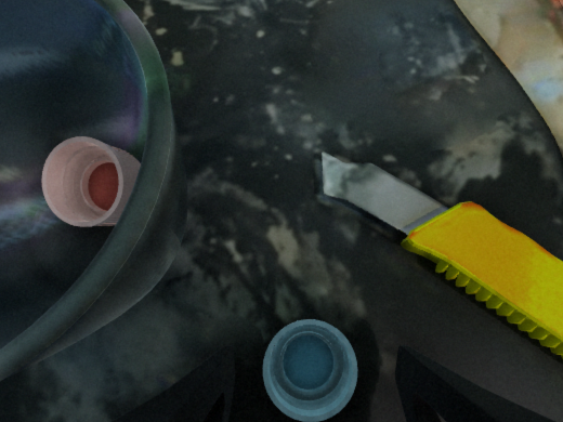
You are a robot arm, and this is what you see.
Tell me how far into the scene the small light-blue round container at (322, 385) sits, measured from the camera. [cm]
Somewhere near 9.8 cm.
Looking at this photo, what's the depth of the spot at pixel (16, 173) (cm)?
Depth: 12.2 cm.
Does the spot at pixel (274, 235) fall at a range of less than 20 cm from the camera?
Yes
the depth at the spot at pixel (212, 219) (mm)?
Maybe 126 mm.
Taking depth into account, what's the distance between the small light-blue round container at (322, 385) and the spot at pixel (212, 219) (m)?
I'd say 0.080 m.
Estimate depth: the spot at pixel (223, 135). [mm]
It's 140 mm away.
